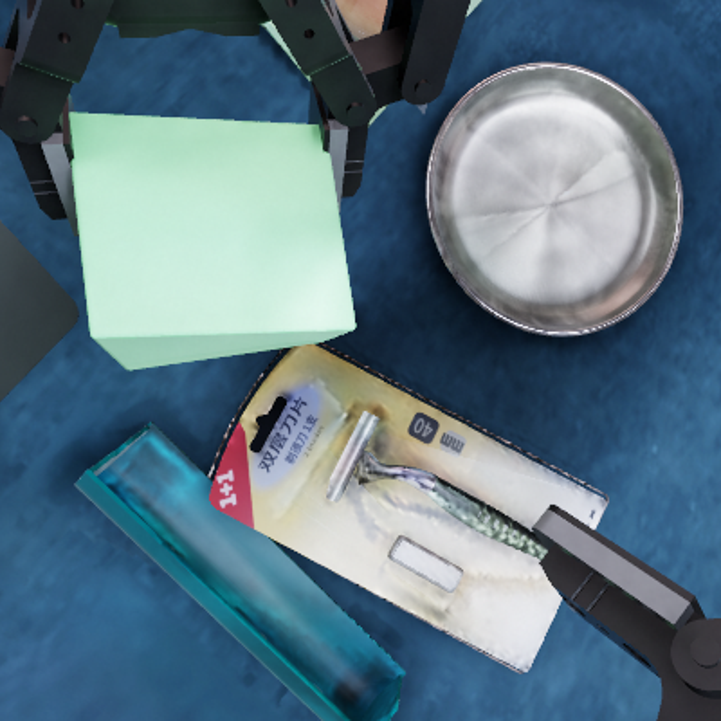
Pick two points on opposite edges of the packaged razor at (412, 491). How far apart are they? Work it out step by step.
Physical size ≈ 9.4 cm
Edges: (361, 587), (454, 413)
Size in the image = √((454 − 361)² + (587 − 413)²) = 197 px
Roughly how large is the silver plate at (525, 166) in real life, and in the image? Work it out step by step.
Physical size ≈ 13.9 cm
Edges: (457, 101), (651, 295)
Size in the image = √((651 − 457)² + (295 − 101)²) = 274 px
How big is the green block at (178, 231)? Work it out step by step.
Physical size ≈ 6.8 cm
Edges: (79, 243), (338, 214)
Size in the image = √((338 − 79)² + (243 − 214)²) = 261 px
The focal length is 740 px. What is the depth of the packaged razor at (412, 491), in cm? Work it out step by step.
Depth = focal length × physical size / size in the image = 740 × 9.4 / 197 = 35.3 cm
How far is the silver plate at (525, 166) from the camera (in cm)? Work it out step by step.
Depth = focal length × physical size / size in the image = 740 × 13.9 / 274 = 37.5 cm
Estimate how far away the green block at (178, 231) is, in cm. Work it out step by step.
Depth = focal length × physical size / size in the image = 740 × 6.8 / 261 = 19.3 cm
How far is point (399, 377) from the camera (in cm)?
36.8
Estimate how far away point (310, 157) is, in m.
0.21
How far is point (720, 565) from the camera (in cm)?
40.5
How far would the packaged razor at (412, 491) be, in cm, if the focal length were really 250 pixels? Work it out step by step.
Depth = focal length × physical size / size in the image = 250 × 9.4 / 197 = 11.9 cm
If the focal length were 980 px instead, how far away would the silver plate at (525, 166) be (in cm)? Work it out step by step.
Depth = focal length × physical size / size in the image = 980 × 13.9 / 274 = 49.7 cm
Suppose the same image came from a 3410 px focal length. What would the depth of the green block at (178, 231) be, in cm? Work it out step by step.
Depth = focal length × physical size / size in the image = 3410 × 6.8 / 261 = 88.8 cm
